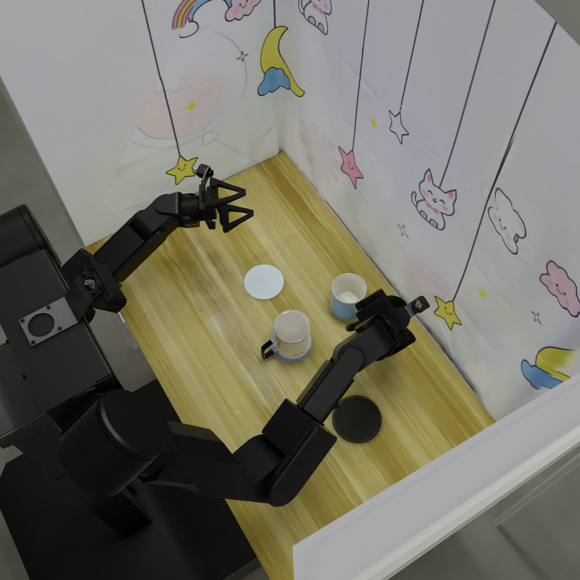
**Question:** The blue mug seen at 346,309 is how far from the camera?
(A) 0.9 m
(B) 0.5 m
(C) 1.6 m
**Answer:** (C) 1.6 m

**Question:** The white mug seen at 290,331 is how far from the camera?
(A) 0.4 m
(B) 0.8 m
(C) 0.2 m
(D) 1.6 m
**Answer:** (D) 1.6 m

**Question:** The spot at pixel 227,494 is how far from the camera?
(A) 0.9 m
(B) 1.2 m
(C) 1.7 m
(D) 2.4 m
**Answer:** (B) 1.2 m

**Question:** The black round coaster seen at 354,416 is how far from the camera?
(A) 1.6 m
(B) 0.6 m
(C) 2.5 m
(D) 1.0 m
**Answer:** (A) 1.6 m

**Question:** The white round coaster seen at 271,277 is how far from the camera?
(A) 0.9 m
(B) 1.8 m
**Answer:** (B) 1.8 m

**Question:** The spot at pixel 364,180 is how far from the camera?
(A) 1.6 m
(B) 7.4 m
(C) 0.8 m
(D) 3.5 m
**Answer:** (A) 1.6 m

**Question:** From where this photo was taken, how far away is the spot at pixel 443,293?
(A) 1.6 m
(B) 2.5 m
**Answer:** (A) 1.6 m

